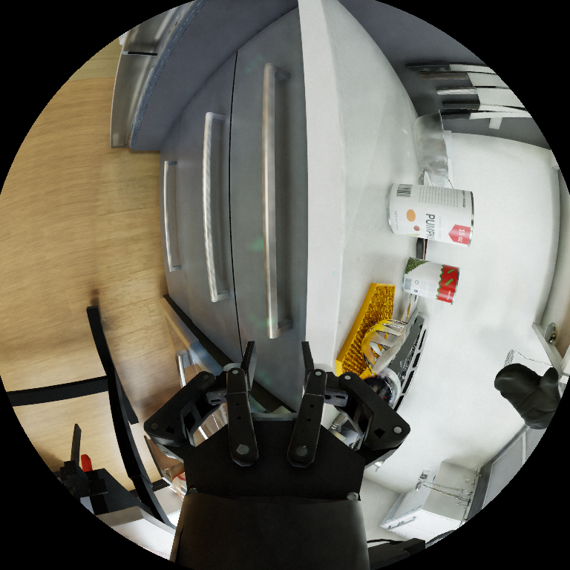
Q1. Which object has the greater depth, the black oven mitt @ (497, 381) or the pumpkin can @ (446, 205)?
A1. The black oven mitt

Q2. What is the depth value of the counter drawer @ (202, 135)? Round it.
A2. 33 centimetres

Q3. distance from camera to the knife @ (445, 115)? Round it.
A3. 31 centimetres

